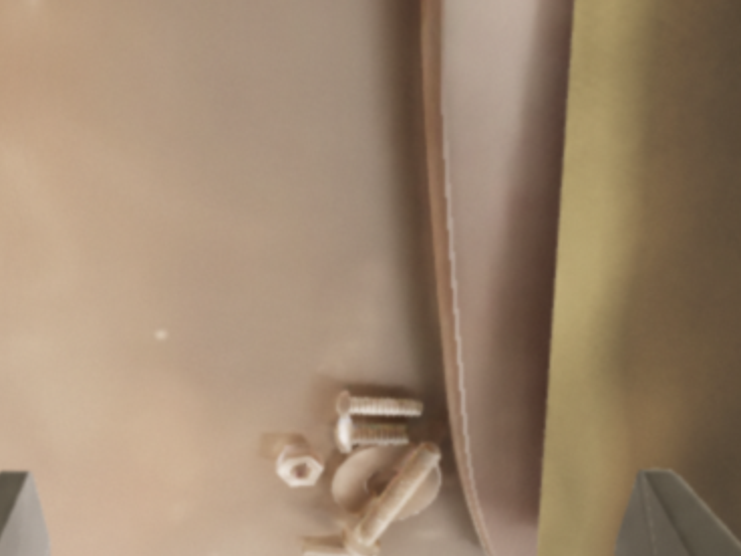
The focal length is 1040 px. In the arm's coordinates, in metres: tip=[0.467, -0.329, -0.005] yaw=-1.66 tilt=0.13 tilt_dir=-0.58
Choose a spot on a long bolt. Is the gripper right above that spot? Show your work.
Long bolt: at (369, 528)
Going straight down, the gripper lands at: (288, 103)
Error right in the picture ≈ 0.016 m
Error up in the picture ≈ -0.097 m
Picture right, in the arm's axes = (cos(yaw), sin(yaw)) = (cos(-1.66), sin(-1.66)) = (-0.089, -0.996)
Picture up, in the arm's axes = (-sin(yaw), cos(yaw)) = (0.996, -0.089)
Move = error right · picture right + error up · picture up = 0.016 · (-0.089, -0.996) + (-0.097) · (0.996, -0.089) = (-0.098, -0.007) m
Target = tip + move = (0.467, -0.329) + (-0.098, -0.007) = (0.369, -0.336) m
Distance to move = √((-0.098)² + (-0.007)²) = 0.098 m
Lined up (within 0.02 m)? 0.098 ≥ 0.02, so no
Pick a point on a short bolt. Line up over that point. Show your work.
Short bolt: at (351, 438)
Going straight down, the gripper lands at: (288, 103)
Error right in the picture ≈ 0.011 m
Error up in the picture ≈ -0.070 m
Picture right, in the arm's axes = (cos(yaw), sin(yaw)) = (cos(-1.66), sin(-1.66)) = (-0.089, -0.996)
Picture up, in the arm's axes = (-sin(yaw), cos(yaw)) = (0.996, -0.089)
Move = error right · picture right + error up · picture up = 0.011 · (-0.089, -0.996) + (-0.070) · (0.996, -0.089) = (-0.071, -0.005) m
Target = tip + move = (0.467, -0.329) + (-0.071, -0.005) = (0.396, -0.334) m
Distance to move = √((-0.071)² + (-0.005)²) = 0.071 m
Lined up before moving (within 0.02 m)? 0.071 ≥ 0.02, so no
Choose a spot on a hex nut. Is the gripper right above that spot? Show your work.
Hex nut: at (282, 470)
Going straight down, the gripper lands at: (288, 103)
Error right in the picture ≈ -0.002 m
Error up in the picture ≈ -0.081 m
Picture right, in the arm's axes = (cos(yaw), sin(yaw)) = (cos(-1.66), sin(-1.66)) = (-0.089, -0.996)
Picture up, in the arm's axes = (-sin(yaw), cos(yaw)) = (0.996, -0.089)
Move = error right · picture right + error up · picture up = -0.002 · (-0.089, -0.996) + (-0.081) · (0.996, -0.089) = (-0.080, 0.009) m
Target = tip + move = (0.467, -0.329) + (-0.080, 0.009) = (0.387, -0.320) m
Distance to move = √((-0.080)² + 0.009²) = 0.081 m
Lined up (within 0.02 m)? 0.081 ≥ 0.02, so no
